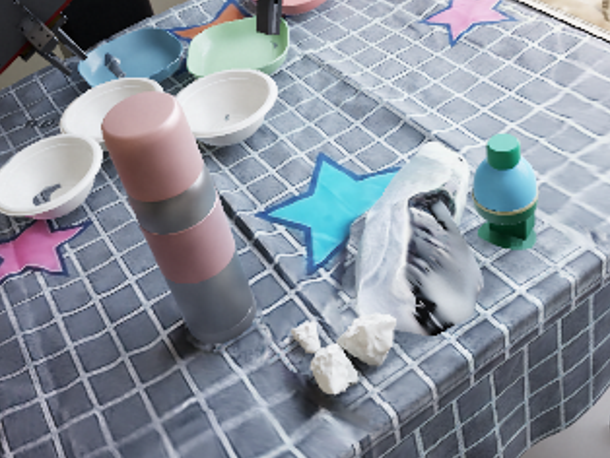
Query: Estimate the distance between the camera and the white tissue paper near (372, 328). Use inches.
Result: 24in
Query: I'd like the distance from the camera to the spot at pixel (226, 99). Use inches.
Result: 38in
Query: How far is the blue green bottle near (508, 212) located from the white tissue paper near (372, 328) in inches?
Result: 6in
